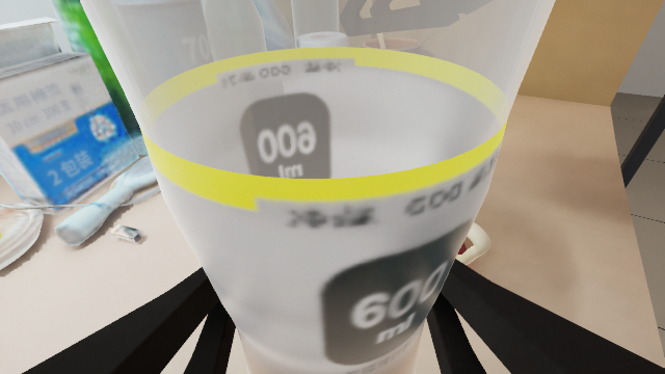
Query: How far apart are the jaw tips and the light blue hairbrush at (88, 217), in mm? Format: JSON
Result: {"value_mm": 274}
